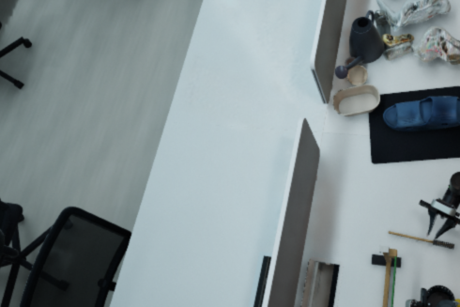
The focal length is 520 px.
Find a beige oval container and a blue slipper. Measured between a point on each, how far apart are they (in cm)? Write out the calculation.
Beige oval container: at (369, 99), depth ≈ 211.4 cm
Blue slipper: at (426, 117), depth ≈ 197.2 cm
Difference in the image plane ≈ 20.6 cm
Depth difference = 211.4 − 197.2 = 14.2 cm
Straight-line distance = √(difference in the image plane² + depth difference²) = √(20.6² + 14.2²) = 25.0 cm
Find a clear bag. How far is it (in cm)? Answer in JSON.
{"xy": [421, 6], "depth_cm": 212.7}
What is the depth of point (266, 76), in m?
2.302
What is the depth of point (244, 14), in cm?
248.8
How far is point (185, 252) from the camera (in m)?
2.042
